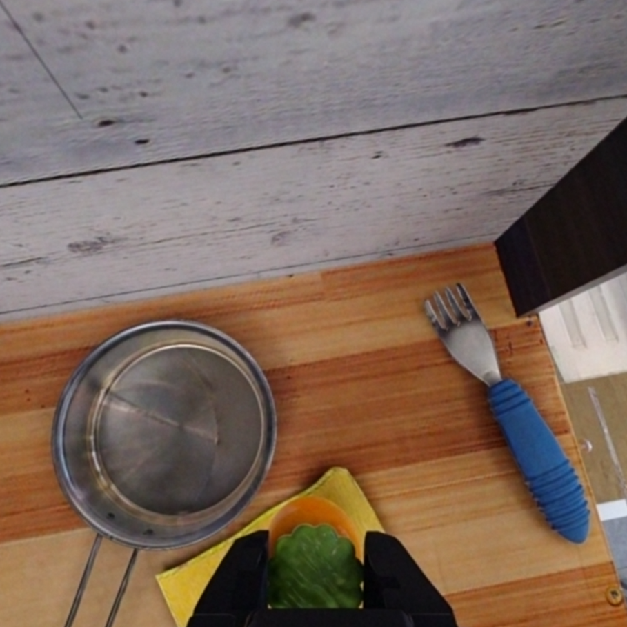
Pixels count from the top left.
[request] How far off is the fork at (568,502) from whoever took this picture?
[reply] Maybe 214 mm.
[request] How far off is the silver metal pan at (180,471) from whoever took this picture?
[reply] Maybe 223 mm.
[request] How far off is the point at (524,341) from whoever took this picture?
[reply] Maybe 247 mm.
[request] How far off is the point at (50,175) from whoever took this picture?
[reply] Maybe 127 mm.
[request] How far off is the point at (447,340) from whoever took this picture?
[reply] Maybe 244 mm.
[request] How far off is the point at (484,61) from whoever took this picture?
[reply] Maybe 116 mm.
